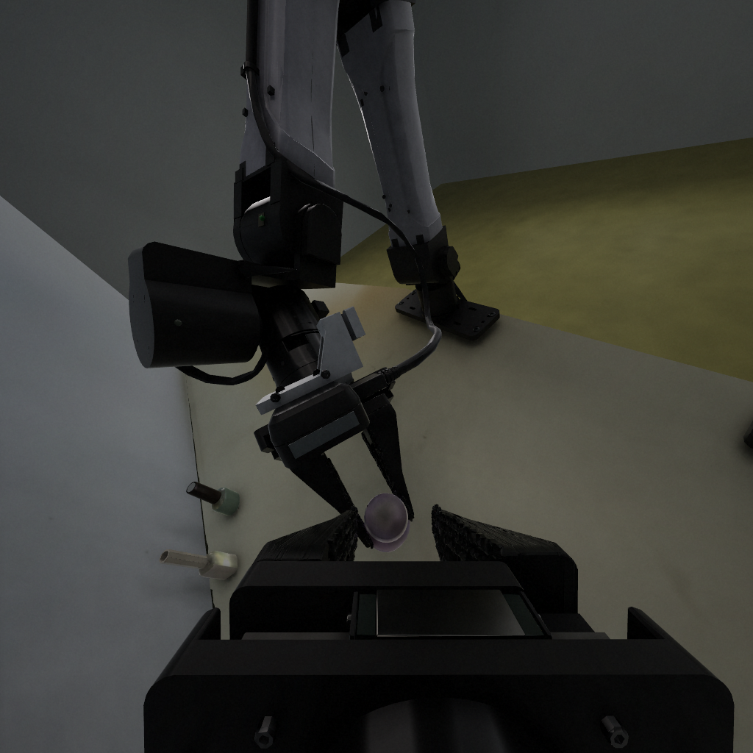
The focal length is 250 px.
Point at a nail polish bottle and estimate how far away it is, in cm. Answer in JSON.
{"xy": [210, 562], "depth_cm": 29.3}
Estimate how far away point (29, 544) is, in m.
0.210
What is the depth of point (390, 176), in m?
0.302
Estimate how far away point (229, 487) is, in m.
0.410
